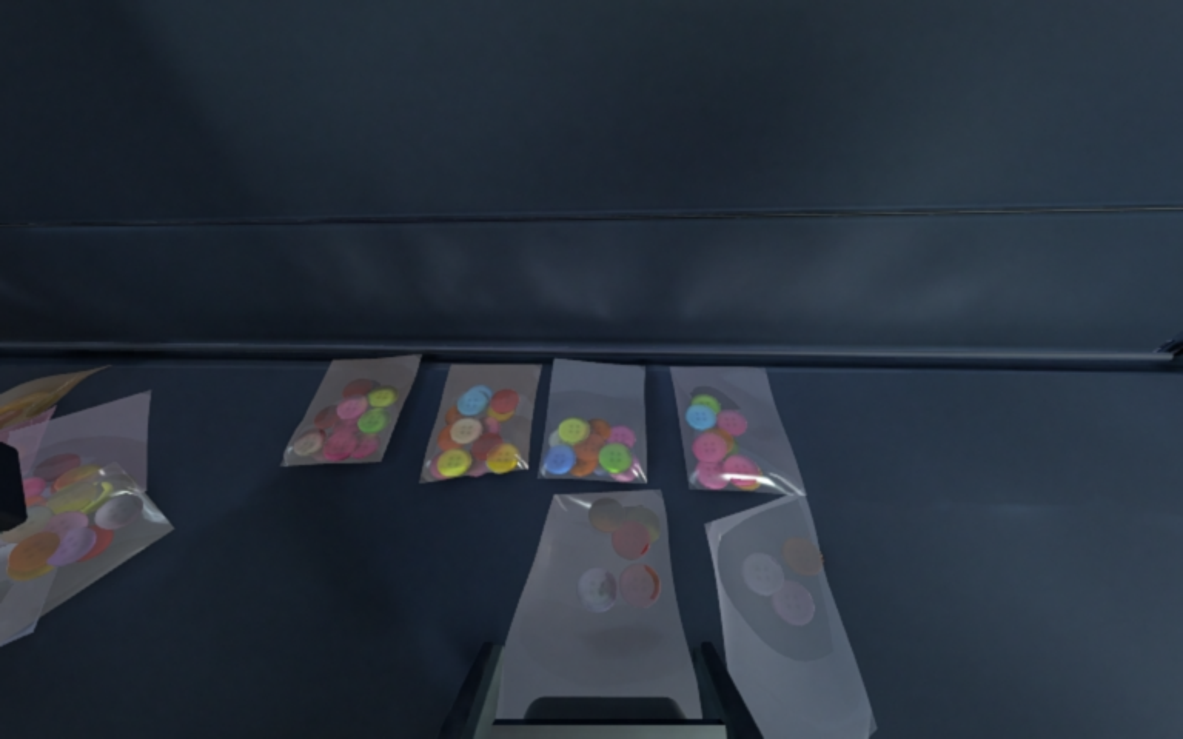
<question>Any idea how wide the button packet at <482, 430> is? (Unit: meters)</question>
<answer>0.047 meters</answer>
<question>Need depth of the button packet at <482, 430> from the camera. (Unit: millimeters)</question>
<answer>200 millimeters</answer>
